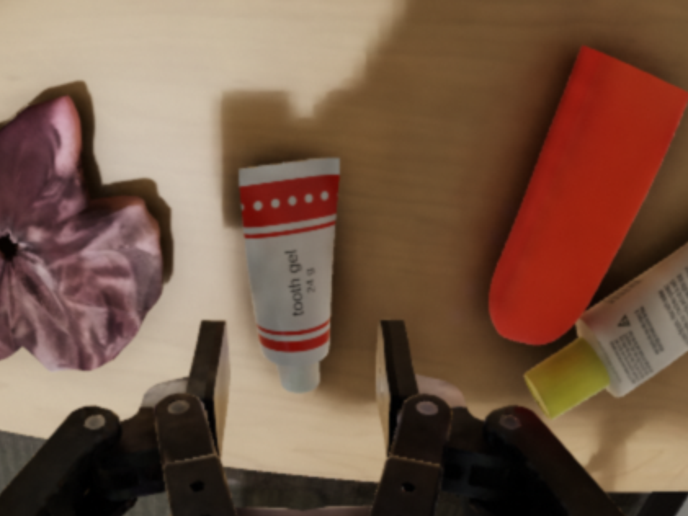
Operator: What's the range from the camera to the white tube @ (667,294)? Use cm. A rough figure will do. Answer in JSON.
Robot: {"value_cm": 22}
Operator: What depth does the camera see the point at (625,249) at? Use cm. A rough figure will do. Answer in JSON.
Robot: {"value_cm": 24}
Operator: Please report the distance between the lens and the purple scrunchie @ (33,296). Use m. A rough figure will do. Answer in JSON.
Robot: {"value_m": 0.21}
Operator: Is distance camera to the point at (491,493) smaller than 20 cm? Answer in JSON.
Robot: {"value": true}
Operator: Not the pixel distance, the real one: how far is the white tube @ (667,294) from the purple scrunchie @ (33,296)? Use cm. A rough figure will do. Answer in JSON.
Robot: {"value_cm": 23}
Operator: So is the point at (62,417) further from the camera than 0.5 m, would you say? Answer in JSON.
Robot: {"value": false}
